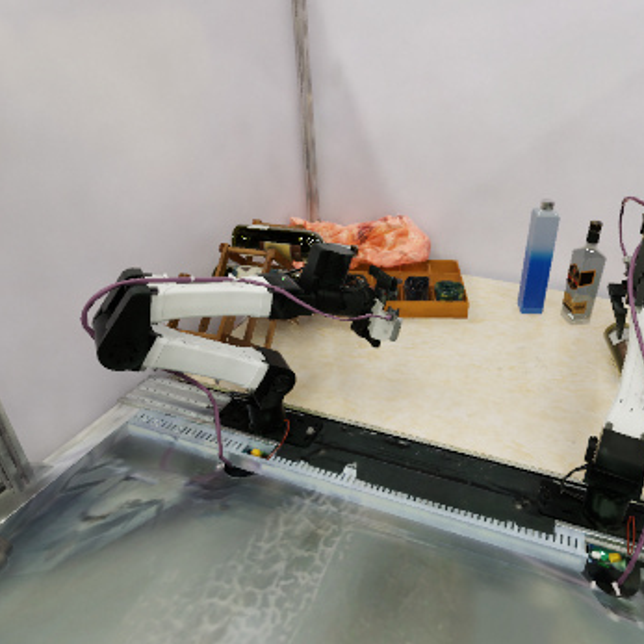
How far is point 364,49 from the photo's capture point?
1319 millimetres

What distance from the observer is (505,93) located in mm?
1200

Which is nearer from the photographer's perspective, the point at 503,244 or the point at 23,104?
the point at 23,104

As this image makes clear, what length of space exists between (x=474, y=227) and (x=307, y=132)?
570 mm

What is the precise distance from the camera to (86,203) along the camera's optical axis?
0.941m

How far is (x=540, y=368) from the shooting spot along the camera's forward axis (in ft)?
3.533

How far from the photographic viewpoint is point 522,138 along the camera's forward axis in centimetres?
123.3

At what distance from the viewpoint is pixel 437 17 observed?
119.3 cm

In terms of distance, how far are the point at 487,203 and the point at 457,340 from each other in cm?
45.0

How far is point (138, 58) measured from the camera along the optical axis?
959mm

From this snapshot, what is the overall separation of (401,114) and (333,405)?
84.4 centimetres

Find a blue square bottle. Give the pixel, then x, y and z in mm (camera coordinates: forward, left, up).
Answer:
[535, 273], at (1202, -558, 124)

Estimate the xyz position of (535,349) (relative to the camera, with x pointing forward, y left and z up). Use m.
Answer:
(1.137, -0.524, -0.068)

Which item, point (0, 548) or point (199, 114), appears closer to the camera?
point (0, 548)

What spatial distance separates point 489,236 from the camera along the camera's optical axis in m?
1.413

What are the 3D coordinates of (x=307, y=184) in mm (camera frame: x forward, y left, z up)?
(1570, 27, 432)

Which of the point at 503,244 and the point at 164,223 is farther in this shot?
the point at 503,244

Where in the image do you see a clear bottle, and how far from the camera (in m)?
(576, 309), 1.180 m

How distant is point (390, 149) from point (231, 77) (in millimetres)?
480
